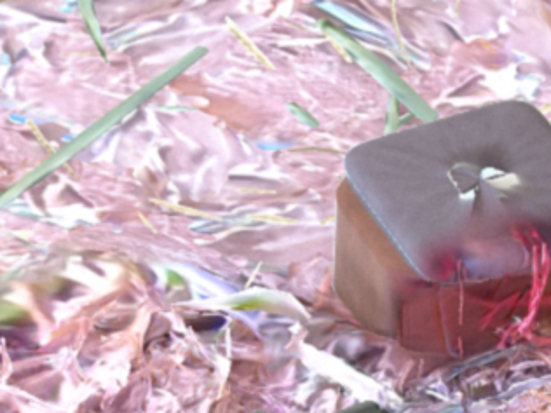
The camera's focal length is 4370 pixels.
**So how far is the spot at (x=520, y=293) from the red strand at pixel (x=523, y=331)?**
Roughly 5 cm

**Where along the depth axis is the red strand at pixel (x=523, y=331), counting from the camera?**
Roughly 449 cm

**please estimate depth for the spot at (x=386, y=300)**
Roughly 448 cm

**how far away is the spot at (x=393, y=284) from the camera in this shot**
Roughly 445 cm

